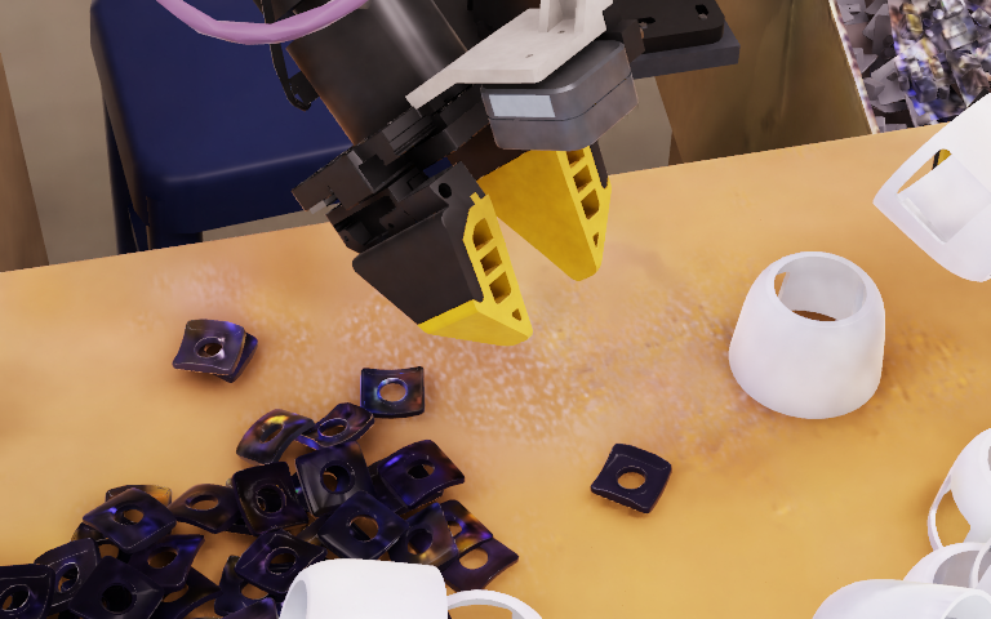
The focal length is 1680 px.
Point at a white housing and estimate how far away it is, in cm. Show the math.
Pixel: (847, 352)
Edges: (797, 416), (820, 251)
Size in pixels = √((820 - 797)² + (416 - 251)²) = 167 px
Actual size ≈ 7.4 cm
Depth = focal length · actual size / size in pixels = 1680 · 7.4 / 167 = 74.4 cm
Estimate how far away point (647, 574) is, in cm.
66.5
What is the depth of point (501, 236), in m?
0.63
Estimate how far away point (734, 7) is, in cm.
115.2
